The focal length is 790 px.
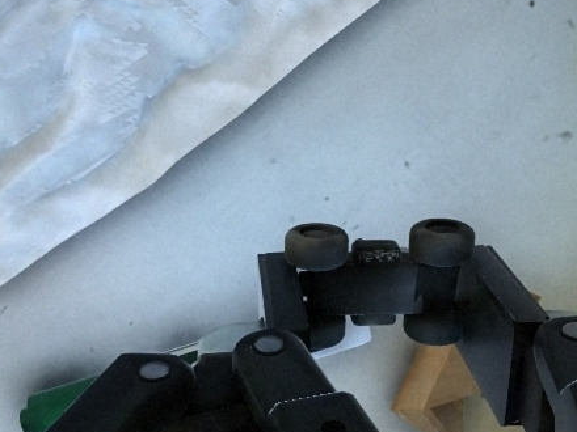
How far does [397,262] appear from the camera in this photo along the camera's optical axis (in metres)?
0.163

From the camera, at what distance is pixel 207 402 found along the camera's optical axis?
0.395 feet

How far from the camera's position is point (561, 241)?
27.6 cm

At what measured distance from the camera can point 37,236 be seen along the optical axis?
24.4 cm

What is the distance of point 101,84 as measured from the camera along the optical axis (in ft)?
0.756

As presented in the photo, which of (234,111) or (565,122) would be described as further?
(565,122)

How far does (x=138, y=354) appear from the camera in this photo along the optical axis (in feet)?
0.403

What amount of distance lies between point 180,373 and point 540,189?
183 mm

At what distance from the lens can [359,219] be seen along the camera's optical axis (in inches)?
10.38

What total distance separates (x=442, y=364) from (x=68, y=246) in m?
0.128

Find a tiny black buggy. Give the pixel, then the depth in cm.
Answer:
[367, 280], 16.3 cm

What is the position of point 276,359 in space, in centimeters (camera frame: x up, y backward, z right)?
(-2.2, -12.2, -0.2)

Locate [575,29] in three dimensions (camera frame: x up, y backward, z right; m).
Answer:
(0.056, -0.251, 0.086)

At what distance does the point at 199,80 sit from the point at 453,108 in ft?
0.262

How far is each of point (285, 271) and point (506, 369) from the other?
0.045m

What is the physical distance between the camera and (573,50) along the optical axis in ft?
0.832
